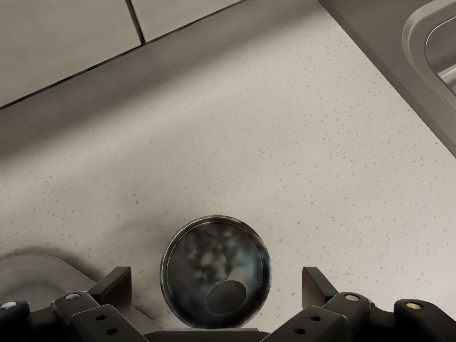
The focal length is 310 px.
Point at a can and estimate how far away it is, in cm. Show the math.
Location: (198, 262)
Opposite edges: (159, 271), (272, 271)
Apparent size = 272 - 159 = 113 px
True size ≈ 5.4 cm
Depth = focal length × true size / apparent size = 310 × 5.4 / 113 = 14.8 cm
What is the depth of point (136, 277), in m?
0.244
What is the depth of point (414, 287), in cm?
24.2
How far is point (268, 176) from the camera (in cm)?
27.2
